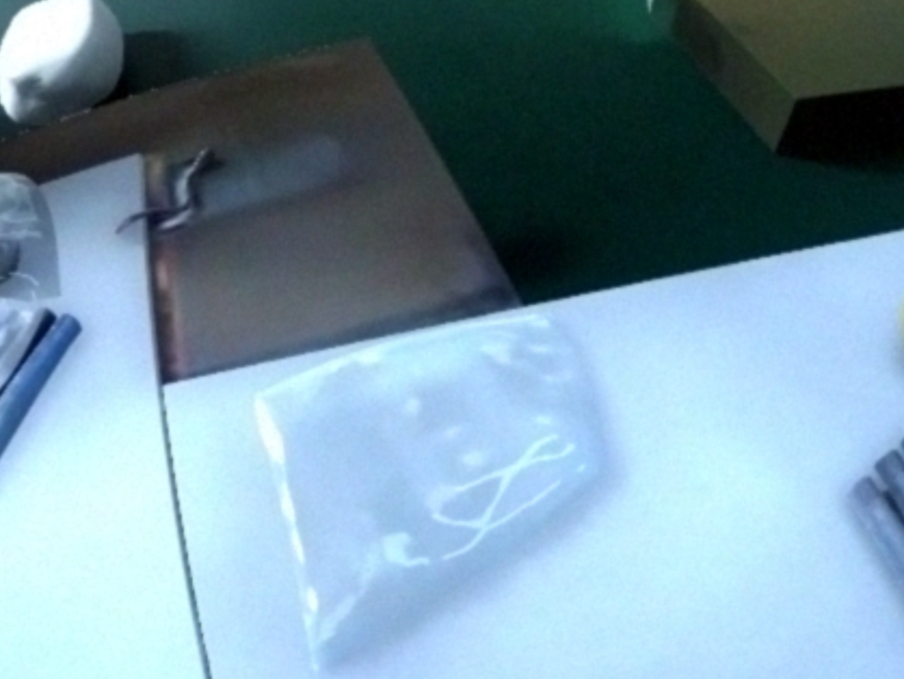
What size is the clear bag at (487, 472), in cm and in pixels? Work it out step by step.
Actual size ≈ 13.4 cm
Endpoints: (285, 522), (605, 443)
Size in the image = sqrt((605 - 285)^2 + (522 - 443)^2) = 330 px
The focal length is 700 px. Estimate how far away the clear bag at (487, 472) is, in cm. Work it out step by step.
Distance from the camera = focal length * actual size / size in the image = 700 * 13.4 / 330 = 28.4 cm
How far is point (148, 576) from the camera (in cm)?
26.4
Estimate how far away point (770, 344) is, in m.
0.31
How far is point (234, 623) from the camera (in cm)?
25.3
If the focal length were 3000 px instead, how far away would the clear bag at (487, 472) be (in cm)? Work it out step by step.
Distance from the camera = focal length * actual size / size in the image = 3000 * 13.4 / 330 = 121.8 cm
